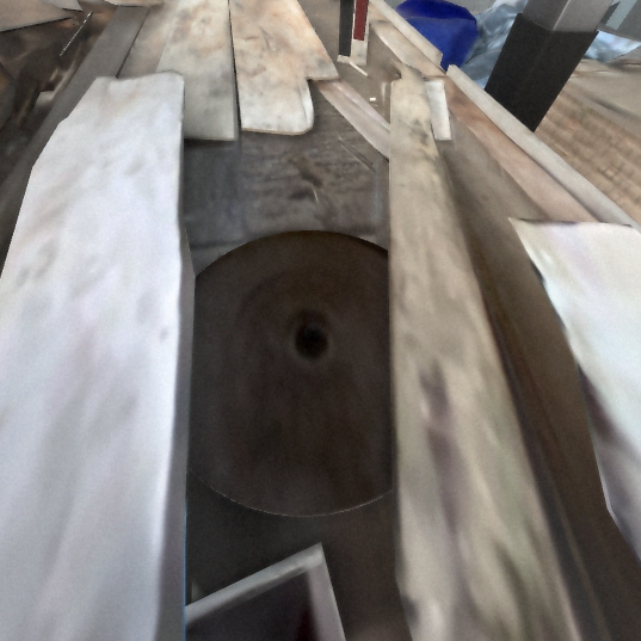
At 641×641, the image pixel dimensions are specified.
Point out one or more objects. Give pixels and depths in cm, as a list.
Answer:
- wood strip [341,102]: 46.9 cm
- pale wood board [271,71]: 52.0 cm

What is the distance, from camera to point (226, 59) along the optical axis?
542mm

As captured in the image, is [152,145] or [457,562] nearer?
[457,562]

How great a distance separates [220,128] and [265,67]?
26.2cm

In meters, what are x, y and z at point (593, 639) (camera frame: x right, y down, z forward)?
(0.137, 0.158, 0.121)

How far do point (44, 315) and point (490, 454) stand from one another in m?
0.31

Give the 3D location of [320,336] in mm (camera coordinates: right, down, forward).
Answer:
(3, 13, 228)

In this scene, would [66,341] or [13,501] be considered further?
[66,341]

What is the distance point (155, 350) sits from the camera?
0.18 metres

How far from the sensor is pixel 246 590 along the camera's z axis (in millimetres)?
140

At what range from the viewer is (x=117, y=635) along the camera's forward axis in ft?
0.38

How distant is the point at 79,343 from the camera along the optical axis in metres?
0.18

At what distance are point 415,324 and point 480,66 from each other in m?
2.29

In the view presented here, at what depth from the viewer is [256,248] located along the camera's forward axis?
9.91 inches

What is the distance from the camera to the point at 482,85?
4.860ft

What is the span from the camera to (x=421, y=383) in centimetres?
17.9

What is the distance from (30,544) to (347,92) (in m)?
0.68

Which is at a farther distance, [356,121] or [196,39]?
[196,39]
